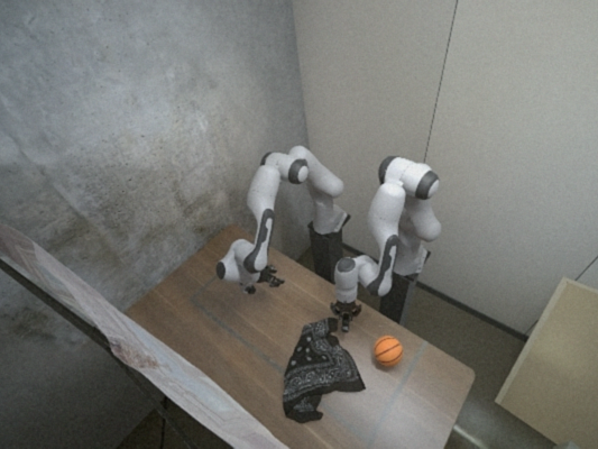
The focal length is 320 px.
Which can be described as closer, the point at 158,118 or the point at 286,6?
the point at 158,118

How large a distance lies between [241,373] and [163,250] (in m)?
0.743

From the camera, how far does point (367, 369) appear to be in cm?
131.4

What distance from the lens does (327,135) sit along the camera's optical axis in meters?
2.099

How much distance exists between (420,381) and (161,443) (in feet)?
5.303

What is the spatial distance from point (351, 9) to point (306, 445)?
1846 mm

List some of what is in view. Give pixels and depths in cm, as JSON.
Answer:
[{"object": "orange ball", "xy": [383, 350], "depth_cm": 125.3}, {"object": "black bandana", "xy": [323, 350], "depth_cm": 137.7}]

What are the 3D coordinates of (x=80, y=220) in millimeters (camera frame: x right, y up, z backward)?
(-864, 16, -1321)

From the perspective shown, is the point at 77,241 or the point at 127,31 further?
the point at 77,241

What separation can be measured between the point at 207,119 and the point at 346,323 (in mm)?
1150

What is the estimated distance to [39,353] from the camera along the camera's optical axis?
1422mm

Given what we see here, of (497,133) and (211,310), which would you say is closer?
(497,133)

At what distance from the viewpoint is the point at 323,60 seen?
5.742 ft

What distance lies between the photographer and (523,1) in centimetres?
106.8

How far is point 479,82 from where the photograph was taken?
1313 mm

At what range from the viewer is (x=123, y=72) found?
1218 mm

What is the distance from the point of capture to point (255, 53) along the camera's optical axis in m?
1.616

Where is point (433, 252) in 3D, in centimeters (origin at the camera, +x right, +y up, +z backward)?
(92.8, -18.8, -214.3)
